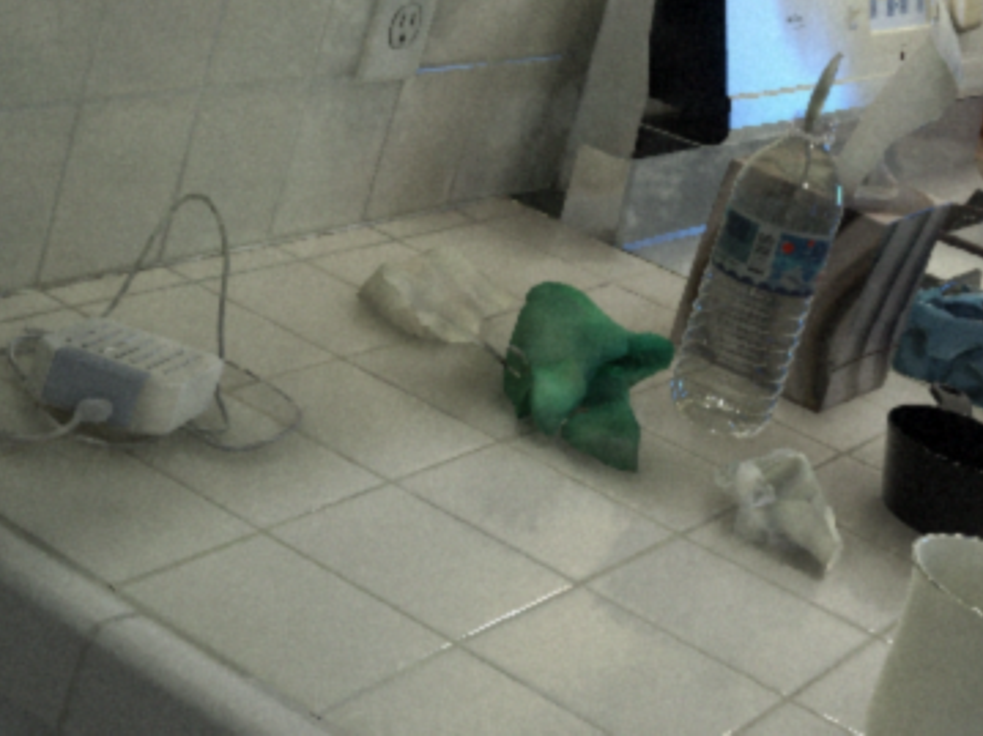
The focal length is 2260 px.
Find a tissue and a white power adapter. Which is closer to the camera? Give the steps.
Tissue: at (932, 80), depth ≈ 136.9 cm
White power adapter: at (162, 376), depth ≈ 109.0 cm
Depths: 109.0 < 136.9
Closer: white power adapter
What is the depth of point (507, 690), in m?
0.955
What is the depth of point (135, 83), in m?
1.269
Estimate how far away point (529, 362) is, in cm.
125.4
